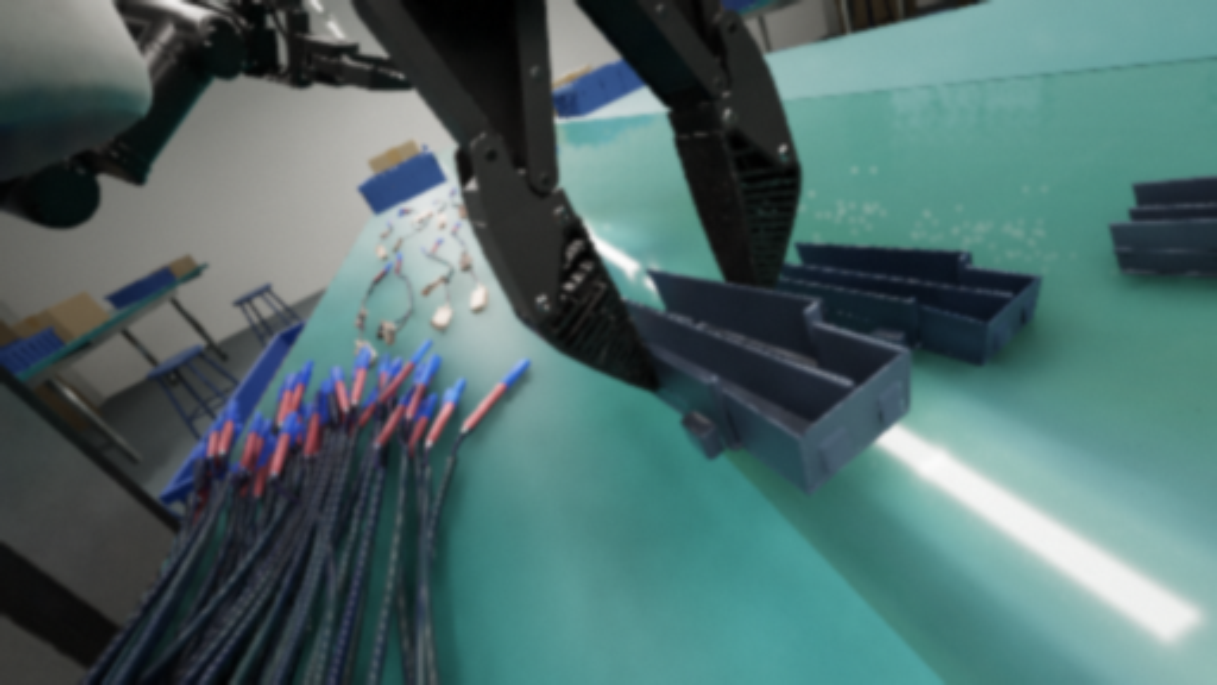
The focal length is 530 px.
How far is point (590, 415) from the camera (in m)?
0.310
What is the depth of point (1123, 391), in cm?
19.0
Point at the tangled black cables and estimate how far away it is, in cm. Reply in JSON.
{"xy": [341, 664], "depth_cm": 19.4}
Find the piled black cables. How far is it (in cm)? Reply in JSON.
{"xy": [174, 591], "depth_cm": 24.5}
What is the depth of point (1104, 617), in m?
0.139
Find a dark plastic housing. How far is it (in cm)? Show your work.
Pixel: (752, 355)
Endpoints: (732, 450), (788, 292)
Size in pixels = √((788 − 732)² + (450 − 292)²) = 168 px
Real size ≈ 5.3 cm
Distance = focal length × real size / size in pixels = 530 × 5.3 / 168 = 16.7 cm
